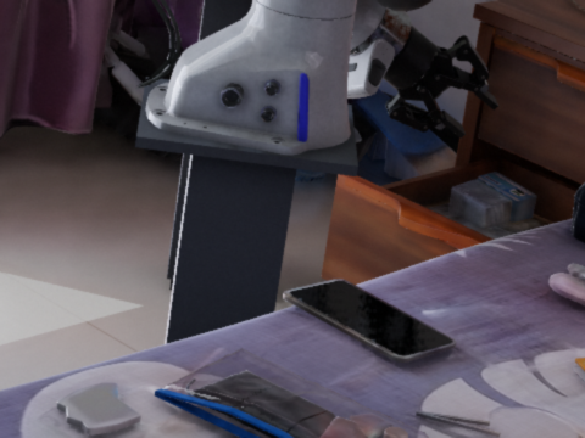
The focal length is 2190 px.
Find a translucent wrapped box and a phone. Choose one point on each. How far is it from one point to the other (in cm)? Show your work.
Translucent wrapped box: at (478, 201), depth ≈ 303.6 cm
Phone: at (382, 324), depth ≈ 198.1 cm
Offset across the image ≈ 17.6 cm
Depth offset = 303.6 - 198.1 = 105.5 cm
Straight-line distance = √(offset across the image² + depth offset²) = √(17.6² + 105.5²) = 107.0 cm
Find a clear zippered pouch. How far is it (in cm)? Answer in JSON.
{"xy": [234, 368], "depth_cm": 182.1}
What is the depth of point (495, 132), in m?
3.119
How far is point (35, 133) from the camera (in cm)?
356.7
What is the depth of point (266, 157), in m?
2.312
